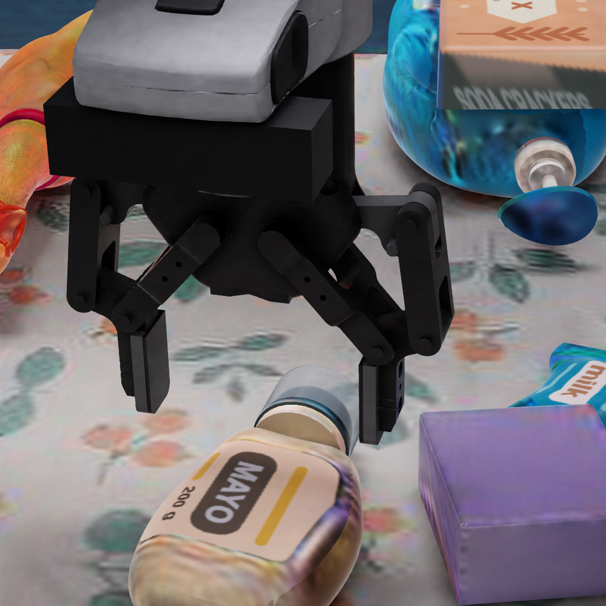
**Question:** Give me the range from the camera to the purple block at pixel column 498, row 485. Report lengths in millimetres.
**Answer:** 699 mm

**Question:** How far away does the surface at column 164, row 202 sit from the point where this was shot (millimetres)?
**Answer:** 662 mm

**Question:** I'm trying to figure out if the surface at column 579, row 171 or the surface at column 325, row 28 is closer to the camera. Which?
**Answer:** The surface at column 325, row 28

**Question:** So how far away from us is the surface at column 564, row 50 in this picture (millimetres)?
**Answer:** 942 mm

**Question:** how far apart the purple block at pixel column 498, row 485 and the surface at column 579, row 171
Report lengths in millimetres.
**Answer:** 331 mm

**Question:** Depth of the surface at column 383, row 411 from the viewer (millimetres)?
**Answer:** 684 mm

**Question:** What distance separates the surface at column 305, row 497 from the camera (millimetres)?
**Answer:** 697 mm

